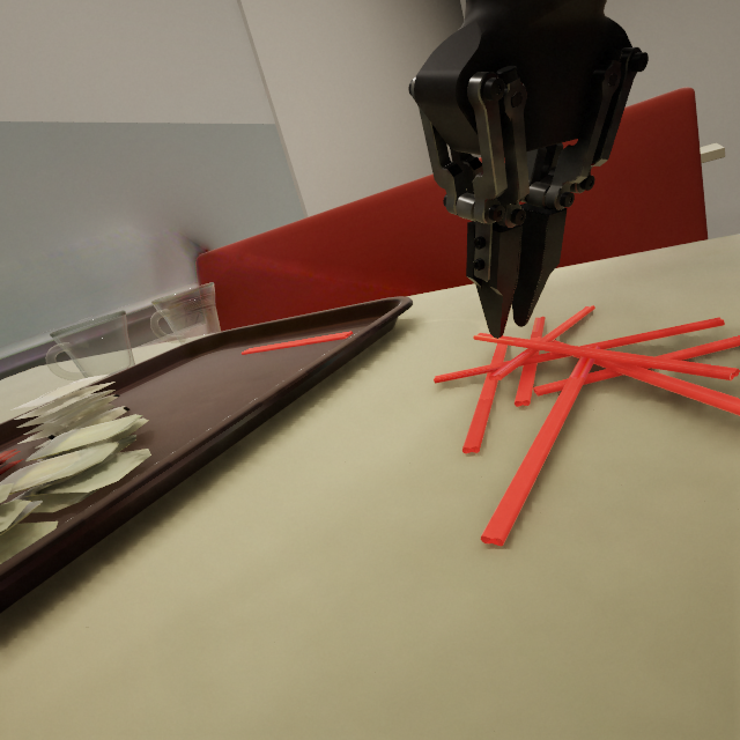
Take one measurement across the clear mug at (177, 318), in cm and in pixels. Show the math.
Physical size ≈ 9.0 cm
Opposite edges: (150, 327), (216, 307)
Size in pixels = √((216 - 150)² + (327 - 307)²) = 69 px
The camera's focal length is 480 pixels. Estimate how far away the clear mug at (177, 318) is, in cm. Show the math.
Distance = focal length · physical size / size in pixels = 480 · 9.0 / 69 = 62.6 cm
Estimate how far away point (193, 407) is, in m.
0.348
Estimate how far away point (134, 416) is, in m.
0.304
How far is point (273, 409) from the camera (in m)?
0.277
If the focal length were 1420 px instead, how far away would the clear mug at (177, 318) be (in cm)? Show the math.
Distance = focal length · physical size / size in pixels = 1420 · 9.0 / 69 = 185.2 cm
